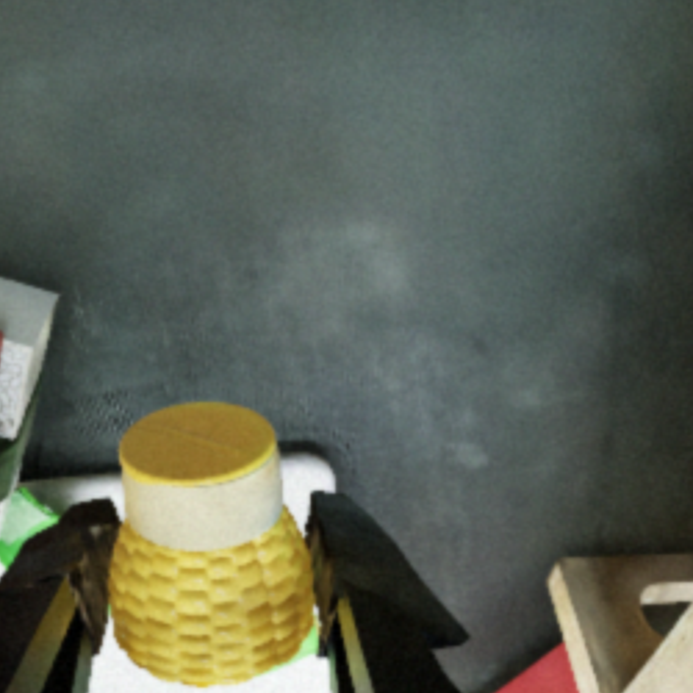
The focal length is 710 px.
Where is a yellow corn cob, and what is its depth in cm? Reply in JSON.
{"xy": [220, 600], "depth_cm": 11.1}
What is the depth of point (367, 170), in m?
0.143
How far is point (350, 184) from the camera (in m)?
0.145
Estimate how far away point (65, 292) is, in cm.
16.3
